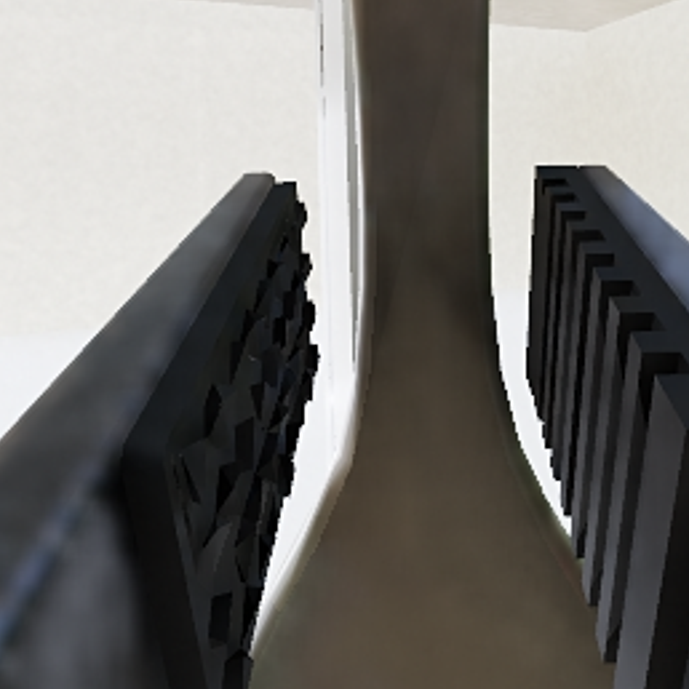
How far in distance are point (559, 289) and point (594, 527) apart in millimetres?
18

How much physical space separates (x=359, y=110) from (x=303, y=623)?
0.054 meters

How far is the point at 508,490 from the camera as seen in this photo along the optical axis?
72mm

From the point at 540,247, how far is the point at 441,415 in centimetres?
2.1

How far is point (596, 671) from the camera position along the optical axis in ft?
0.247

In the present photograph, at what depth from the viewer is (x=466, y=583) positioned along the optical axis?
0.245 feet

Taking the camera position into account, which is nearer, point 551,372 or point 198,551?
point 198,551

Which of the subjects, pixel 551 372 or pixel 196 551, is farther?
pixel 551 372

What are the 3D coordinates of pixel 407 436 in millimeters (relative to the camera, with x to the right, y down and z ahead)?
(7, 9, 71)

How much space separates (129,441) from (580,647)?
2.38 inches

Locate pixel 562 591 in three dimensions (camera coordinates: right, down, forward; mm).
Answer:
(23, 25, 74)

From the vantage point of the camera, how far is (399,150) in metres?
0.065

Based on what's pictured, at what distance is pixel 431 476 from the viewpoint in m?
0.072

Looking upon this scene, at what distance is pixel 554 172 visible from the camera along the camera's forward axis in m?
0.059

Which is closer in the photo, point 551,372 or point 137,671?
point 137,671

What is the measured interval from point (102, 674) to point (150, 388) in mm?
12

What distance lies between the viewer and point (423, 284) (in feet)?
0.221

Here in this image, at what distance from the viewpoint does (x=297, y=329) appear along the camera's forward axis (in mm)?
65

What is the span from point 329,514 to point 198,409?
0.040 metres

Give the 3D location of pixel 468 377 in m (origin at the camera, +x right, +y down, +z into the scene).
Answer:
(0.013, 0.003, 0.069)

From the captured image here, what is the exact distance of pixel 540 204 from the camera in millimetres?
59
